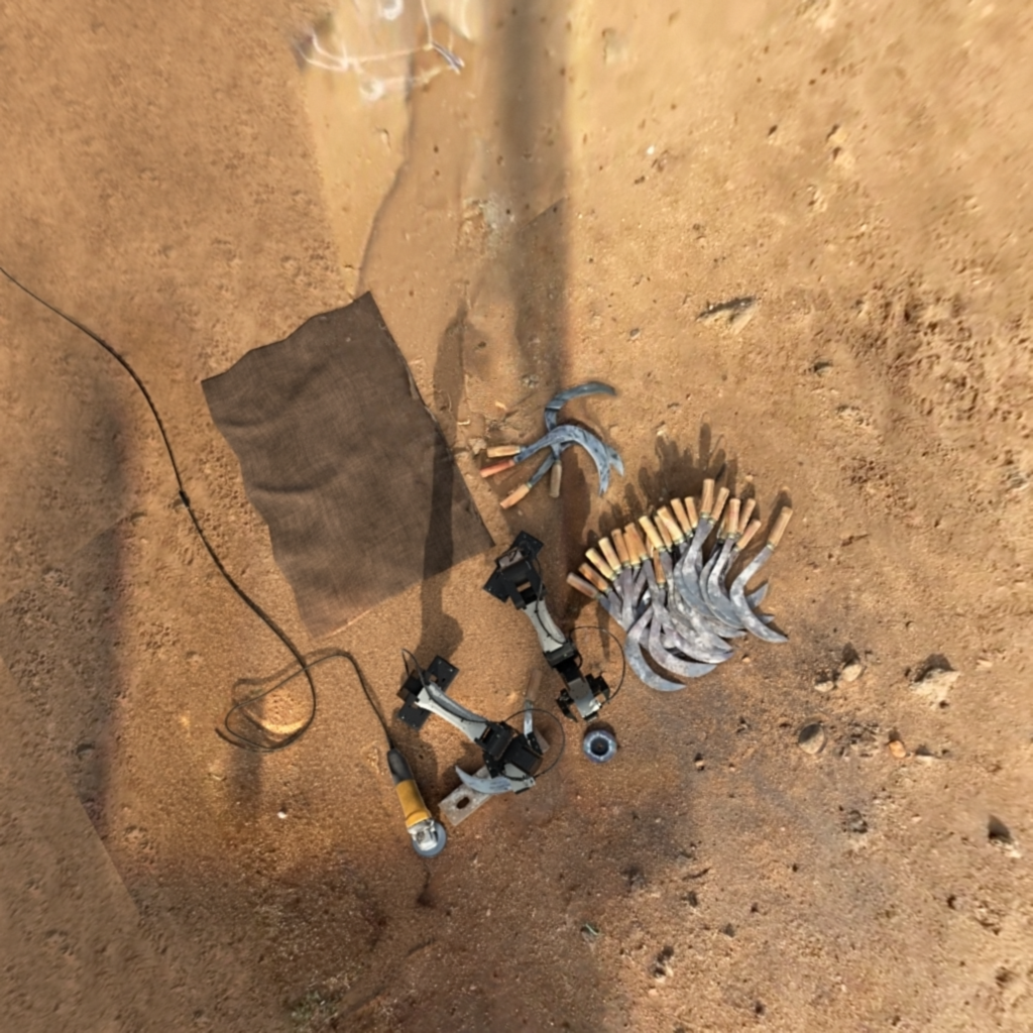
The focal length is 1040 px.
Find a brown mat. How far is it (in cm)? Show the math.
Pixel: (310, 404)
Endpoints: (254, 507), (437, 421)
Size in pixels = √((437 - 254)² + (507 - 421)²) = 202 px
Real size ≈ 62.9 cm
Distance from the camera = focal length × real size / size in pixels = 1040 × 62.9 / 202 = 323.8 cm
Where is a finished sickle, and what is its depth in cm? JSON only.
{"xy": [558, 431], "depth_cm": 317.3}
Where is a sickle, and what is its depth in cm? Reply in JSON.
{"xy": [725, 603], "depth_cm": 295.2}
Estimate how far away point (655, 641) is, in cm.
295.7
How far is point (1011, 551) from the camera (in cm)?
293.4
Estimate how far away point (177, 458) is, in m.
3.335
